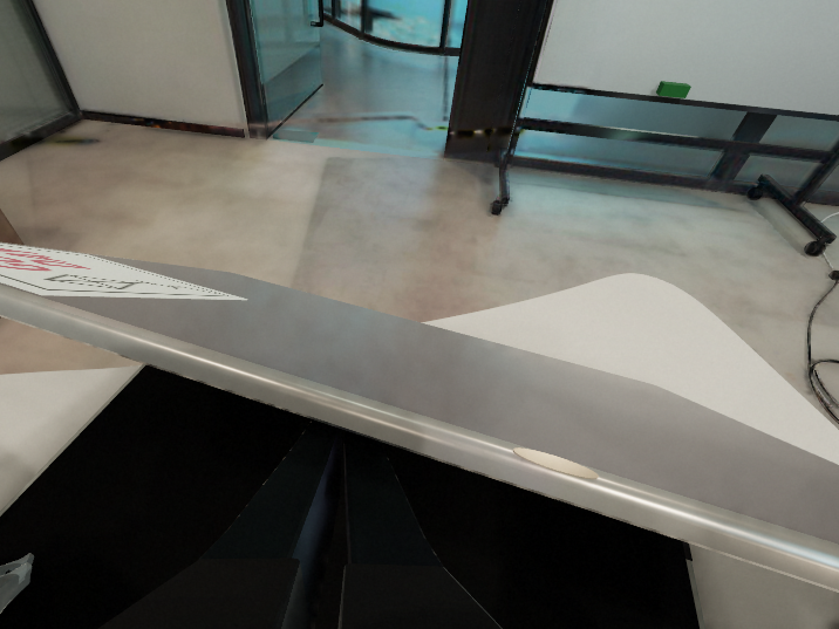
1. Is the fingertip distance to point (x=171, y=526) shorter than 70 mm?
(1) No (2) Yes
1
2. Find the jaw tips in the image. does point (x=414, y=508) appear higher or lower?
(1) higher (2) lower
2
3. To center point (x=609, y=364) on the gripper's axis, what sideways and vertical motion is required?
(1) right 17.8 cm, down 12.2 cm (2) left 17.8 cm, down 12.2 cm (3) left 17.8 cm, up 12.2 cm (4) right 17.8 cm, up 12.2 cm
1
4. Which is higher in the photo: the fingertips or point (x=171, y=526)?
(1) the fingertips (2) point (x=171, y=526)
1
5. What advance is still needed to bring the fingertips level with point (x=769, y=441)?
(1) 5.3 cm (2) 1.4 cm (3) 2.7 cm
3
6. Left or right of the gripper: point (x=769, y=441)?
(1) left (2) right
2
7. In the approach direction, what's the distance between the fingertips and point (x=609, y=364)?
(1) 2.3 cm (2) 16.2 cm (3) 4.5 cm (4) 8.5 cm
2
